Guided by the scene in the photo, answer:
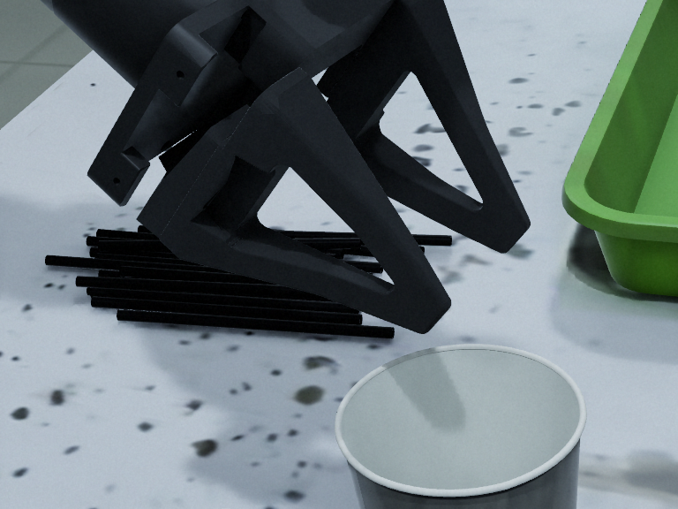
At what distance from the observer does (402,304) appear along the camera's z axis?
0.443m

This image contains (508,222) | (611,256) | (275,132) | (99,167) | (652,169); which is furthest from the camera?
(652,169)

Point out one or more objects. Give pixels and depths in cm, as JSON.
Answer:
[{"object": "black straw", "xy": [251, 324], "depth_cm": 65.8}]

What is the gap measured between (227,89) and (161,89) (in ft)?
0.206

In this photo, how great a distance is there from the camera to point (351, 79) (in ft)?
1.610

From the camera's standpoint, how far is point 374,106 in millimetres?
490

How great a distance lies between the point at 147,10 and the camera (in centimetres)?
44.9

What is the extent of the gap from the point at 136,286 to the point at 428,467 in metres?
0.234

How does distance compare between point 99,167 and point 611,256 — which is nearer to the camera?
point 99,167

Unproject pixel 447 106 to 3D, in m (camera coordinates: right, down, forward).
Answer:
(0.032, -0.044, 0.475)

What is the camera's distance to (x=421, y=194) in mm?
493

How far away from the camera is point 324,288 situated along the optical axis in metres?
0.450

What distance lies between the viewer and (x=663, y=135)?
0.782m

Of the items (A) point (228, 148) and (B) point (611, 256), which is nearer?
(A) point (228, 148)

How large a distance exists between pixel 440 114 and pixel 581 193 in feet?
0.606

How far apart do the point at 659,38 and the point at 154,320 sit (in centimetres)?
31.0

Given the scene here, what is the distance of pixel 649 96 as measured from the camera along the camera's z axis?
2.536 feet

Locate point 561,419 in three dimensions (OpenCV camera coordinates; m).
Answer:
(0.064, 0.048, 0.460)
